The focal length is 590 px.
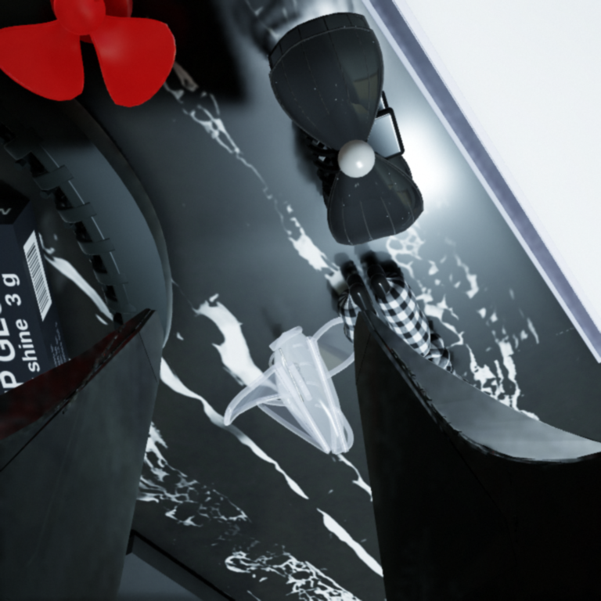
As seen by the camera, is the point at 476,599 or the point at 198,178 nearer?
the point at 476,599

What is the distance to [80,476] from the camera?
0.312ft

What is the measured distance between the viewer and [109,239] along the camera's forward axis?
0.683 ft

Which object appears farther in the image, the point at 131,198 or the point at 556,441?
the point at 131,198

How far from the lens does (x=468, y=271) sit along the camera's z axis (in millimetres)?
250

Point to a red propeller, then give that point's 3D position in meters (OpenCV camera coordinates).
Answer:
(144, 70), at (-0.046, -0.067, 0.175)

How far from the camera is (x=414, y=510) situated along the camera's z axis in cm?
9.6

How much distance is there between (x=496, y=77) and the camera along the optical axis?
203 millimetres

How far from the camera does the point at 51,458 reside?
0.083 meters

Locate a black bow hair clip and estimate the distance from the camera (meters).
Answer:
(353, 128), 0.175 meters

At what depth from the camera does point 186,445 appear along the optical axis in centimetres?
29.3

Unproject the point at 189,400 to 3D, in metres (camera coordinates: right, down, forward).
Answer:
(-0.052, 0.046, 0.277)

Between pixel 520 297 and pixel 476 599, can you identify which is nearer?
pixel 476 599

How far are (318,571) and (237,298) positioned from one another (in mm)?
203

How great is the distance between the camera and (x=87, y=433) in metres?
0.097

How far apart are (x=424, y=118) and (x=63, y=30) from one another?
0.120 m

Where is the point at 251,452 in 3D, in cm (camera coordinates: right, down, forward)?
(-2.5, 7.7, 30.0)

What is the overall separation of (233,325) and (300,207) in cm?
6.1

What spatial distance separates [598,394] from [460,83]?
180 millimetres
